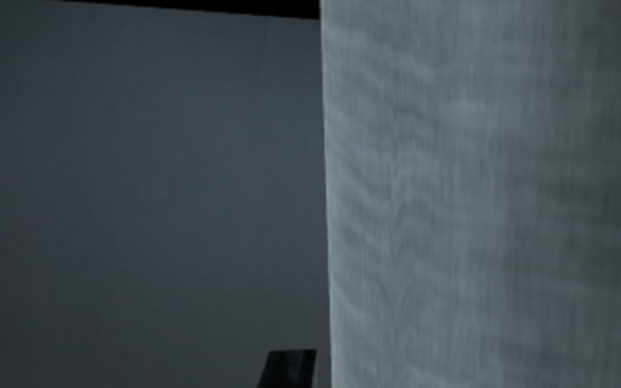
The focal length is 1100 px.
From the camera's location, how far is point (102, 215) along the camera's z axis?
1.882m

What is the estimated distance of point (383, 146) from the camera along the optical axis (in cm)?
18.5

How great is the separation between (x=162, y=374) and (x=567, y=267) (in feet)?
5.918

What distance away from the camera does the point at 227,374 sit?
1828 mm

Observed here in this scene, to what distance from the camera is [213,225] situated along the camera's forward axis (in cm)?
176.0

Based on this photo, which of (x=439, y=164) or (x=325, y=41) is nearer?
(x=439, y=164)

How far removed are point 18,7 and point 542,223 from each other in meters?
1.800

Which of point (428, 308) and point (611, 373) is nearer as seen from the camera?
point (611, 373)

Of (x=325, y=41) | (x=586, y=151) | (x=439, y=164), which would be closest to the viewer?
(x=586, y=151)

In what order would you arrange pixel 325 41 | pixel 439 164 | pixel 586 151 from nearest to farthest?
pixel 586 151
pixel 439 164
pixel 325 41

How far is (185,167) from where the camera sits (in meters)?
1.760

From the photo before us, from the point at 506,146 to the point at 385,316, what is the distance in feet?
0.160

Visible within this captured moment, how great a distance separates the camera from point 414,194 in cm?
17.6

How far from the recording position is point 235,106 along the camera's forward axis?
5.499 feet

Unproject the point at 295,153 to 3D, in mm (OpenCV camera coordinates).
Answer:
(-22, -60, 1641)

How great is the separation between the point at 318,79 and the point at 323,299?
33.9 centimetres

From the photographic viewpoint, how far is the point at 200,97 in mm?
1707

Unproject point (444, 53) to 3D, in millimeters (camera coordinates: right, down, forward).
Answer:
(20, -21, 163)

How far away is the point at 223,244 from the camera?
1.759 metres

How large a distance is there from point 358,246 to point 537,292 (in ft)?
0.169

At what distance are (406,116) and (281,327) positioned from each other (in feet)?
5.191

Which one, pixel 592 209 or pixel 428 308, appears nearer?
pixel 592 209

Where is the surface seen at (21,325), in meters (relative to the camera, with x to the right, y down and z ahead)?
(-0.529, 0.242, 2.051)
